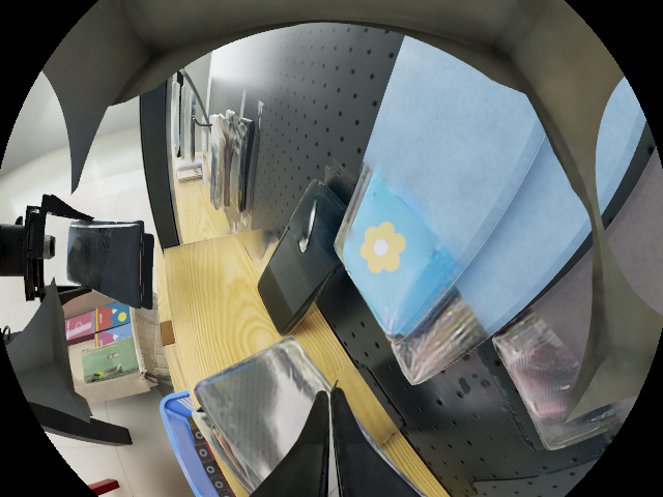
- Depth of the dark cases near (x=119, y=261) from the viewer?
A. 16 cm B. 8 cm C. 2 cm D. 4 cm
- A
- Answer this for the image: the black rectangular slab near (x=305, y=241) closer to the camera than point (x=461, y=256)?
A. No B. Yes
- A
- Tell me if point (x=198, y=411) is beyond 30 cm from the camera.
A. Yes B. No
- B
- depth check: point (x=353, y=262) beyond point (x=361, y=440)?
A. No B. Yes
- B
